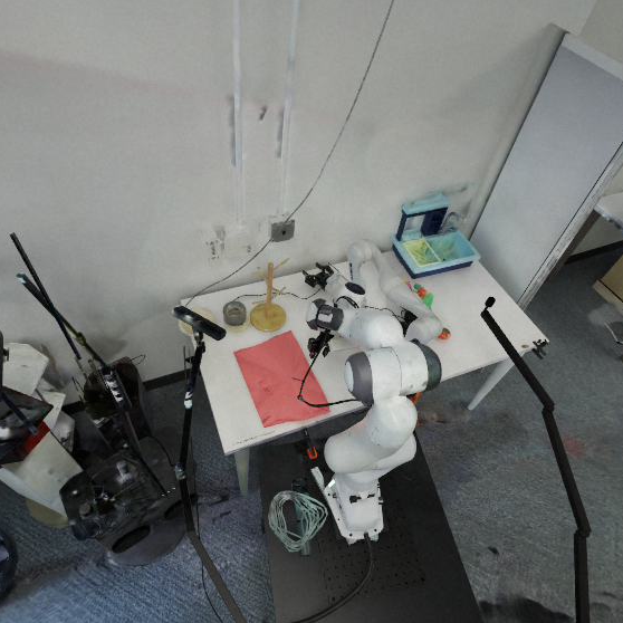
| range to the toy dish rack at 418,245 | 2.31 meters |
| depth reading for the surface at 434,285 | 2.25 meters |
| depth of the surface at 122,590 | 1.93 meters |
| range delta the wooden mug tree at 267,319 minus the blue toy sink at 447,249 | -0.43 meters |
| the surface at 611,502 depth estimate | 2.40 meters |
